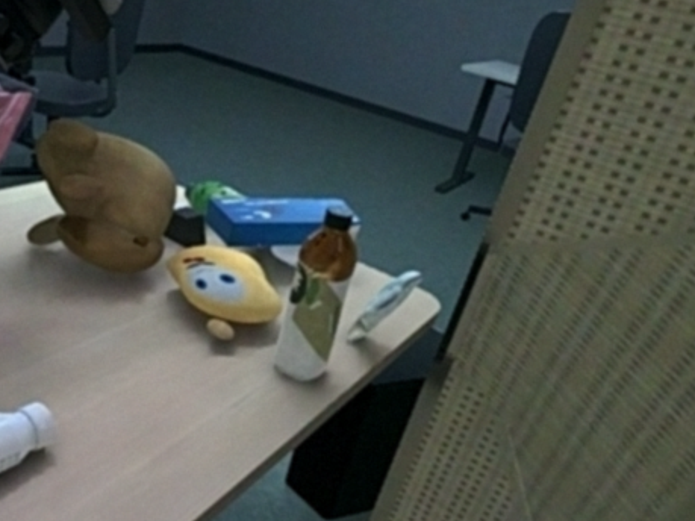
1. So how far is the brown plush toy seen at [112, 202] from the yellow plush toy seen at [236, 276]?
~18.6 centimeters
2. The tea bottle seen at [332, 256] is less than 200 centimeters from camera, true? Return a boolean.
True
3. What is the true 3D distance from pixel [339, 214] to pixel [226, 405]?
~23.5 centimeters
